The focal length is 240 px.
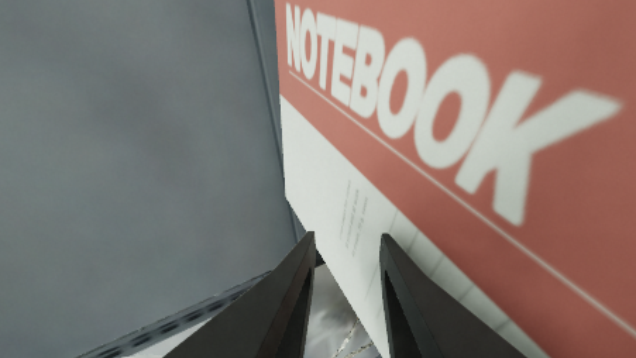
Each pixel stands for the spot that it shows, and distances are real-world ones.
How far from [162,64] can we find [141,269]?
0.189 m

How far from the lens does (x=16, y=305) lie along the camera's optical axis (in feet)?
0.685

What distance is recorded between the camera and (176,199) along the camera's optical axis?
0.239 m

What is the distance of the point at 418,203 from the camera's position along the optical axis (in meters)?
0.080

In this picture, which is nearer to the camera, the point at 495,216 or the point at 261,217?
the point at 495,216

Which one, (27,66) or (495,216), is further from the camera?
(27,66)

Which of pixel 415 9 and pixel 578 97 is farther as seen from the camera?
pixel 415 9

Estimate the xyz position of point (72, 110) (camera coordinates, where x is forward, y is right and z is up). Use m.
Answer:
(0.192, -0.182, 0.051)

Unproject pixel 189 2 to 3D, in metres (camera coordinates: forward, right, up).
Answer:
(0.204, -0.103, 0.145)

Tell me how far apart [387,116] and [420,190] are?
0.091 feet

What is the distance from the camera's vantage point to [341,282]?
0.542 feet

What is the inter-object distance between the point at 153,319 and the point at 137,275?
0.178 feet

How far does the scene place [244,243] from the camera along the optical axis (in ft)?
0.920

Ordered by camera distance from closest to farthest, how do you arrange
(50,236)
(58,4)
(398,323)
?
(398,323) < (58,4) < (50,236)

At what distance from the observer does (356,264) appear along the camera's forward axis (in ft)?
0.450

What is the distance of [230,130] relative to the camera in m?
0.243

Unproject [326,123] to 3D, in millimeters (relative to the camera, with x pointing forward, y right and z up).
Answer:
(123, 5, 28)

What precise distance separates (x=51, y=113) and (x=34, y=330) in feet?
0.600

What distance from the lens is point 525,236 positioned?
53 mm

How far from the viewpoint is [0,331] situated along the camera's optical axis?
0.686 feet

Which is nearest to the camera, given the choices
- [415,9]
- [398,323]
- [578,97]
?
[578,97]

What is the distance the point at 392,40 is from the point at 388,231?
2.77 inches

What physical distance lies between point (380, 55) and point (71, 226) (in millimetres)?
269
